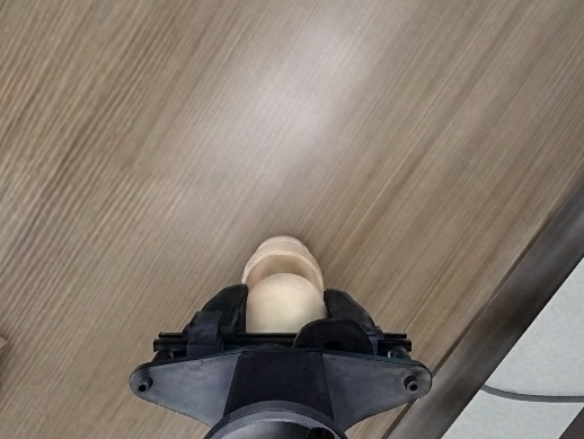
1. In this picture, how far from the camera is the spot at pixel (409, 383)? Answer in mm.
approximately 128 mm
2. Estimate depth: the spot at pixel (372, 413). Answer in mm.
approximately 133 mm
3. Distance between the spot at pixel (284, 423) and the spot at pixel (372, 413) please
Answer in mm.
approximately 62 mm
4. Is the spot at pixel (415, 362) at less than 250 mm from the camera?
yep
5. The spot at pixel (284, 423) and the spot at pixel (1, 351): which is further from the camera?
the spot at pixel (1, 351)
